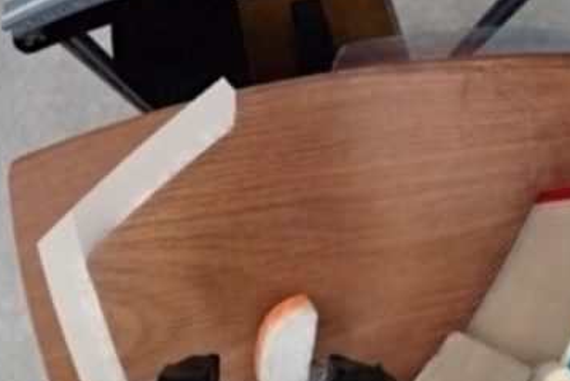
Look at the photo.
pixel (336, 155) lateral side vs the fingertips = Right
pixel (287, 157) left-right offset from the jaws = Right by 0.7 cm
pixel (336, 155) along-axis distance ahead of gripper = 2.8 cm
end effector approach offset of pixel (287, 157) = 2.8 cm
